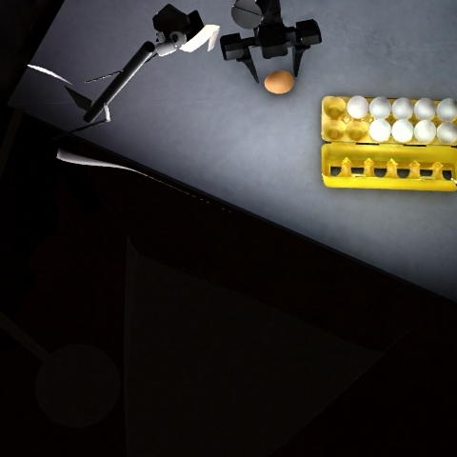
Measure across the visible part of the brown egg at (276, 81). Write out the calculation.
Physical size ~ 5.6 cm
Edge pixels: (264, 81), (294, 81)
Apparent size = 294 - 264 = 30 px
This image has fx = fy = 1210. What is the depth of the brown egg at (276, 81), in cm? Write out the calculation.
Depth = focal length * physical size / apparent size = 1210 * 5.6 / 30 = 225.9 cm
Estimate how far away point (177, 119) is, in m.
2.317
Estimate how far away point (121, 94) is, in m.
2.322
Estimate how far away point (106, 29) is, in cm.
235.4
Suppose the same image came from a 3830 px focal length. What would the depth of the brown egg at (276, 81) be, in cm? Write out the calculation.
Depth = focal length * physical size / apparent size = 3830 * 5.6 / 30 = 714.9 cm
